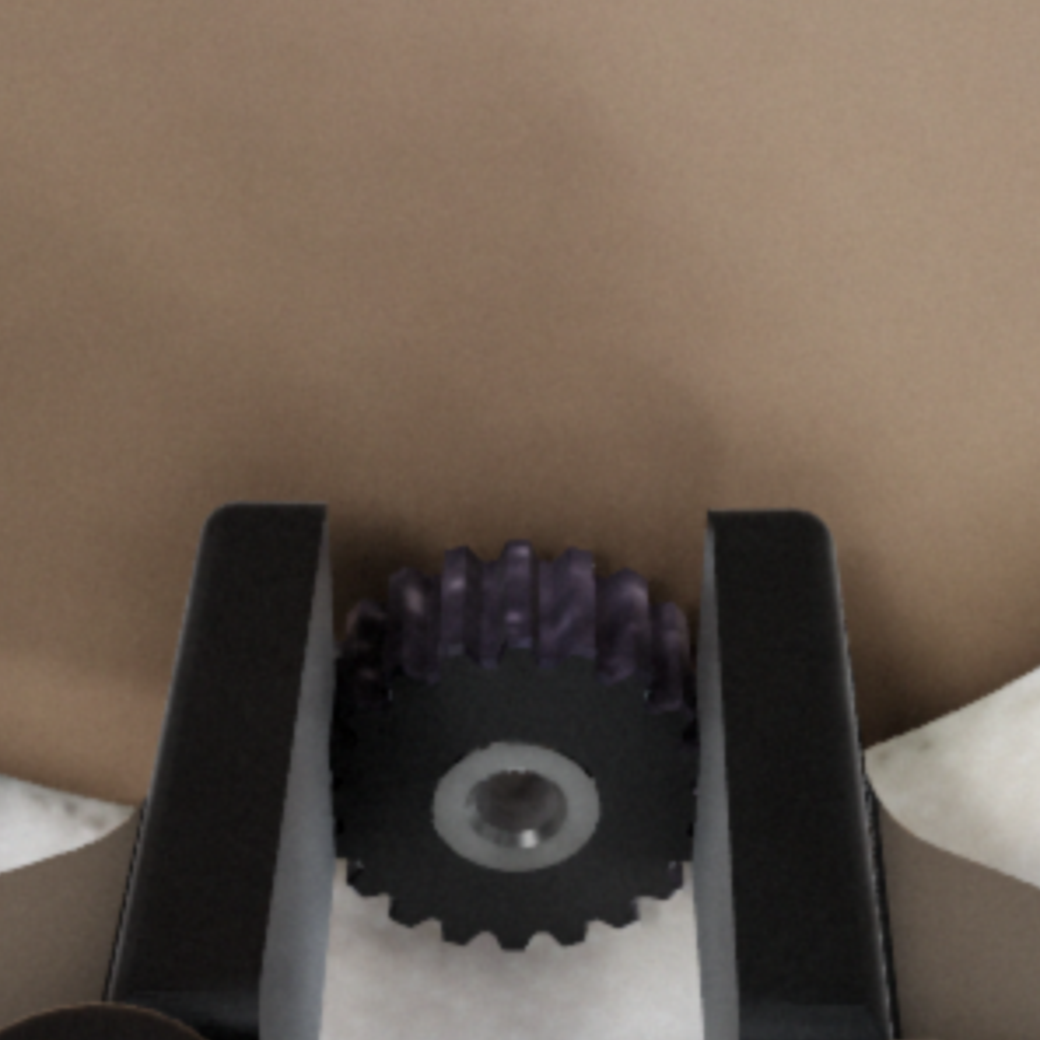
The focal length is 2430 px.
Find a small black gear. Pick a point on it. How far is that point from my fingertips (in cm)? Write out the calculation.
Where the fingertips would meet: at (517, 649), depth ~ 13.1 cm
Small black gear: at (477, 705), depth ~ 12.7 cm
Ahead = object depth - fingertip depth = 12.7 - 13.1 = -0.4 cm
Right of the fingertips ~ -0.2 cm
Down from the fingertips ~ 0.3 cm
Total distance = sqrt(ahead**2 + right**2 + down**2) = sqrt((-0.4)**2 + (-0.2)**2 + 0.3**2) = 0.5 cm
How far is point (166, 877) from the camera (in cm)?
10.0
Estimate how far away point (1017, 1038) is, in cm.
9.8
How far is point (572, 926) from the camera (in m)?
0.137
